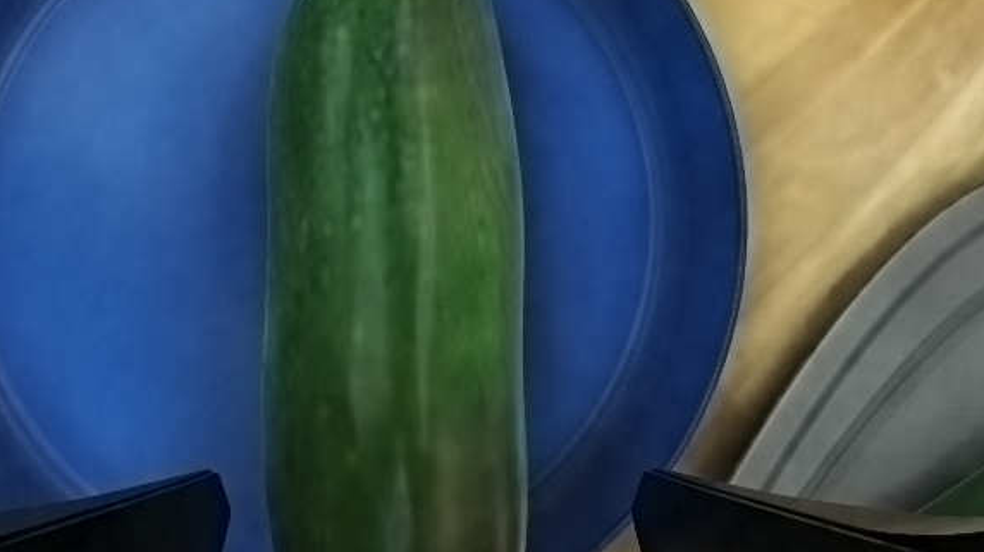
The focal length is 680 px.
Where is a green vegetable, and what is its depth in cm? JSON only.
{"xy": [351, 100], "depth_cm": 9.7}
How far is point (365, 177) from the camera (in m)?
0.096
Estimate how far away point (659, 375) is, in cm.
13.9
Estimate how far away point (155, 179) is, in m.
0.137
